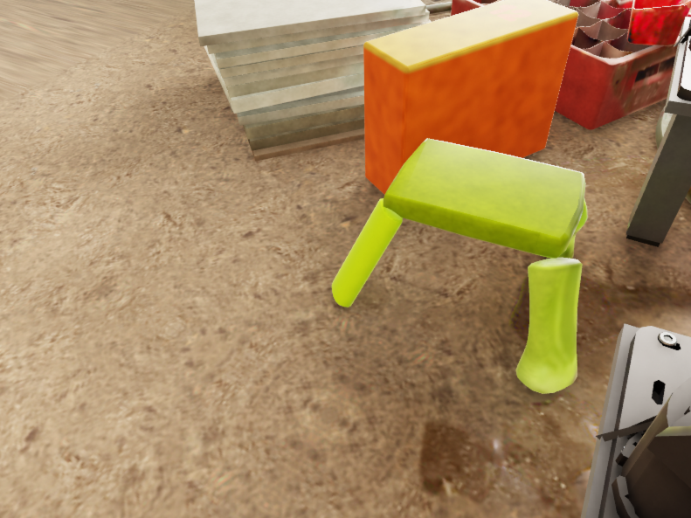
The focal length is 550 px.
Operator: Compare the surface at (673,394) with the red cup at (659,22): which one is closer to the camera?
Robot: surface at (673,394)
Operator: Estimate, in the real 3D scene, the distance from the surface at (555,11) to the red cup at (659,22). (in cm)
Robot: 21.9
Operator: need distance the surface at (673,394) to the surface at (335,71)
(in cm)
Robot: 73.8
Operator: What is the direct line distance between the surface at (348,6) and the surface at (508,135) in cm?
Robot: 30.3
